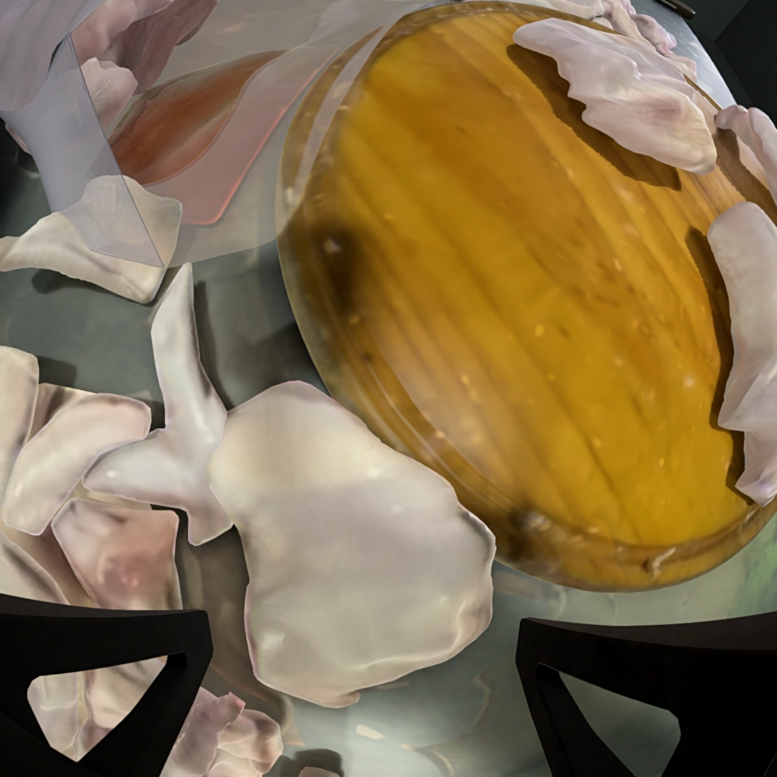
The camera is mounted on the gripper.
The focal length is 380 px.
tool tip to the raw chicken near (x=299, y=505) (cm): 4
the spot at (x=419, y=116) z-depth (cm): 11
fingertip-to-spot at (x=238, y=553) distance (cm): 6
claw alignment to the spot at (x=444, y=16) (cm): right: 3 and up: 25
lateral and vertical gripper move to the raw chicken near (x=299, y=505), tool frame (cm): left: 2 and up: 4
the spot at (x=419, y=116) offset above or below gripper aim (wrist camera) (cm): up: 16
